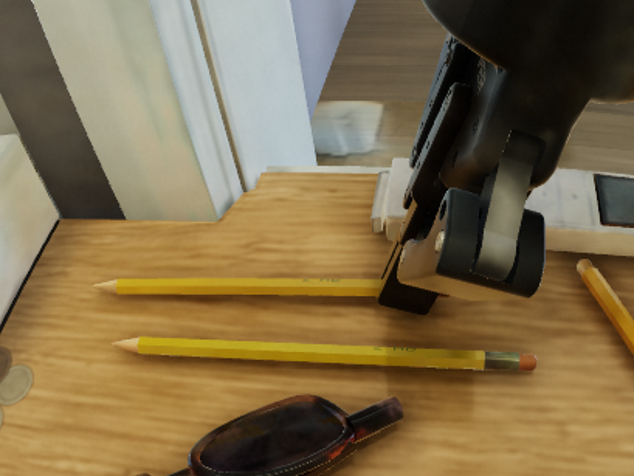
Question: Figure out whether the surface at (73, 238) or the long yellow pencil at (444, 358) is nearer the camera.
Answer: long yellow pencil at (444, 358)

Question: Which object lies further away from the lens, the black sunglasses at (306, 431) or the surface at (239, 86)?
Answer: surface at (239, 86)

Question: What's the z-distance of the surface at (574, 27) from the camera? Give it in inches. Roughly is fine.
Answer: 5

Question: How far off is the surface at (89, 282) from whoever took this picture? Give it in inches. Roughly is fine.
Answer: 12

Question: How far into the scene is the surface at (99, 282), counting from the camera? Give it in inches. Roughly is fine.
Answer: 12

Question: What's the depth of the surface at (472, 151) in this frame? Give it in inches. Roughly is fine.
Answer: 6

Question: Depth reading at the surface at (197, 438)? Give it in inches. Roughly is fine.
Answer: 9

